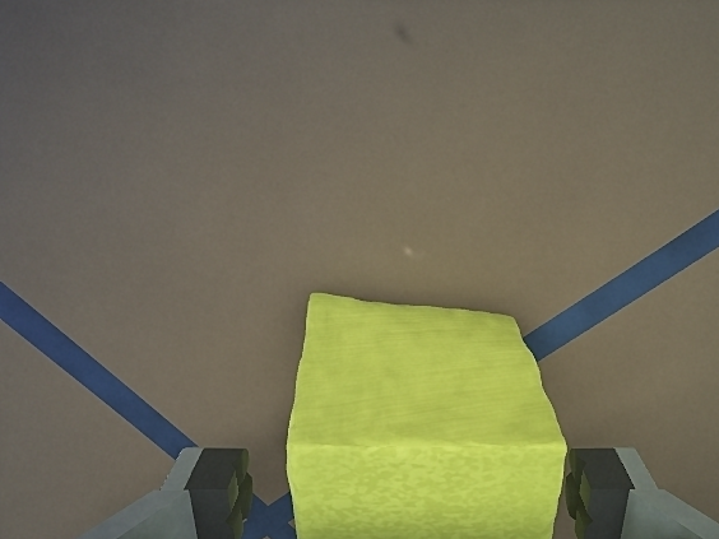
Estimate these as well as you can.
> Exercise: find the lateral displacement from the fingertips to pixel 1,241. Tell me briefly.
I'd say 10.9 centimeters to the left.
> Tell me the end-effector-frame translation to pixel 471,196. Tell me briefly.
I'd say 1.6 centimeters to the right, 5.9 centimeters up and 3.3 centimeters forward.
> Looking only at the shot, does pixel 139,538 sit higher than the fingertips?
No.
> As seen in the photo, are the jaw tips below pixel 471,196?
Yes.
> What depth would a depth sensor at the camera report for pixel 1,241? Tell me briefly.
It's roughly 16.4 centimeters from the lens.
